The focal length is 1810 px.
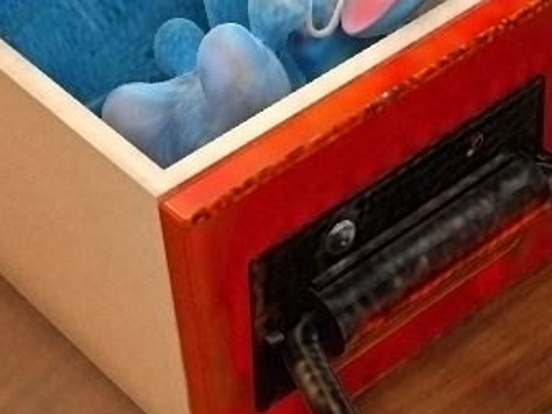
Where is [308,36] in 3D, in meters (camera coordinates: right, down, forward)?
(0.007, -0.038, 0.403)

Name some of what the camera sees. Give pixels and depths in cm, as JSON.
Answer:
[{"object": "drawer", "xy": [416, 201], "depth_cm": 39.3}]

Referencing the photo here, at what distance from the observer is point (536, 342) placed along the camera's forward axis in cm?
43.1

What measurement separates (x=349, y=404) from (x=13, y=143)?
0.315 ft

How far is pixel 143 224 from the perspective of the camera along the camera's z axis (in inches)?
14.36

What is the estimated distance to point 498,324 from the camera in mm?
435

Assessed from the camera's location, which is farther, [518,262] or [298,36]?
[518,262]

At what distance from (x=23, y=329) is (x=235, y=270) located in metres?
0.10

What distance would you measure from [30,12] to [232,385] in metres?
0.11

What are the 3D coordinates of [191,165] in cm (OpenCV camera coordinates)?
(-1.7, -0.8, 35.9)

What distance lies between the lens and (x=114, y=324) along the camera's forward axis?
0.41 metres

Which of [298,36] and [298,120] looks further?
[298,36]

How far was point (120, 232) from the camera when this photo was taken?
0.38 metres

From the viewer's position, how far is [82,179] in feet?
1.24

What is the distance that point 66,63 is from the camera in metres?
0.45

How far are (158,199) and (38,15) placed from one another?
0.10 metres

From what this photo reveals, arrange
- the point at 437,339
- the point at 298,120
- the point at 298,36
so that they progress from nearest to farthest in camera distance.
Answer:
the point at 298,120, the point at 298,36, the point at 437,339

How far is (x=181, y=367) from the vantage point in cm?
38.9
